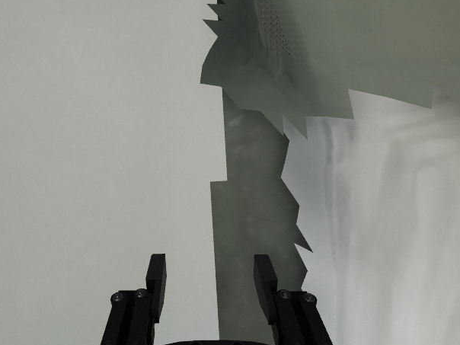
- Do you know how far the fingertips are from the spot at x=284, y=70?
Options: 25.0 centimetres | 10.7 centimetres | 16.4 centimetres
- 10.7 centimetres
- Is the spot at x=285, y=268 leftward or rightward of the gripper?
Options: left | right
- right
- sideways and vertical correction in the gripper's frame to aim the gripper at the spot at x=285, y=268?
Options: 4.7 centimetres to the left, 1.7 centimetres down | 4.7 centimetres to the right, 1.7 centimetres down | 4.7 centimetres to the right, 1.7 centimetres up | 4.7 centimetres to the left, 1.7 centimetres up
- 4.7 centimetres to the right, 1.7 centimetres down
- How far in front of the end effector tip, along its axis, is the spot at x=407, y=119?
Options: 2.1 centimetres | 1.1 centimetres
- 2.1 centimetres
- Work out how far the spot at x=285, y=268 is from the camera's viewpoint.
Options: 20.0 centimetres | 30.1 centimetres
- 20.0 centimetres
